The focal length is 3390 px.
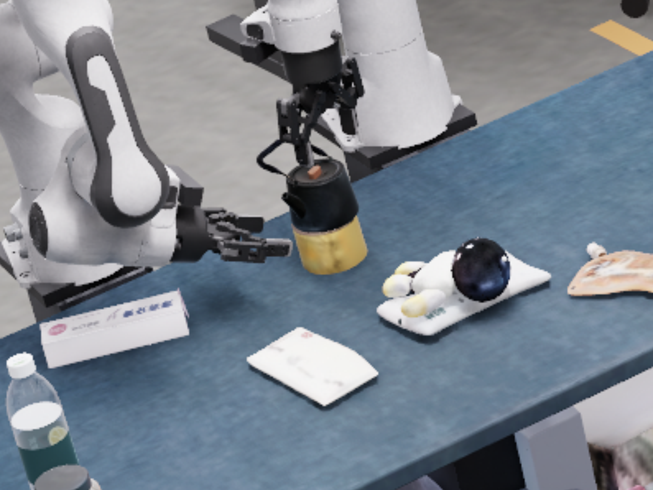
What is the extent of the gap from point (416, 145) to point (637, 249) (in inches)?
19.56

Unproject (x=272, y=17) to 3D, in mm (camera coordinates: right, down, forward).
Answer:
(-68, -286, 4268)

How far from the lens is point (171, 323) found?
436.5 centimetres

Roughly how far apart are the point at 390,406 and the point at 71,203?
1.633 ft

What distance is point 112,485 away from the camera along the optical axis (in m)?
4.079

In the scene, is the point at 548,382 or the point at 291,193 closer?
the point at 548,382

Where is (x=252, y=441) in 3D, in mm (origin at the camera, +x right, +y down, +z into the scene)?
(-89, 238, 4100)

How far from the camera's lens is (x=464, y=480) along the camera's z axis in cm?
492.4

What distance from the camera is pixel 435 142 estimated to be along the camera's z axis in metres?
4.720

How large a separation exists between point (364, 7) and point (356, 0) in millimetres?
15

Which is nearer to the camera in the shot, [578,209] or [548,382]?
[548,382]

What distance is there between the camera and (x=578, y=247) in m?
4.355

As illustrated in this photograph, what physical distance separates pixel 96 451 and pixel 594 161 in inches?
33.01

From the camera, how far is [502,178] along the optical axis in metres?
4.575

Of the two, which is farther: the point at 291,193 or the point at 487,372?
the point at 291,193

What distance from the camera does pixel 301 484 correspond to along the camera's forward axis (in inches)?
156.97

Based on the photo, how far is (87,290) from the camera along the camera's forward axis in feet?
14.943

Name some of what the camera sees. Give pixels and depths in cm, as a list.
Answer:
- black kettle (336,201): 440.3 cm
- yellow tape roll (341,250): 442.6 cm
- white packet (311,359): 421.5 cm
- long white box (157,326): 436.5 cm
- orange spouted pouch (642,265): 423.2 cm
- clear water bottle (46,423): 395.6 cm
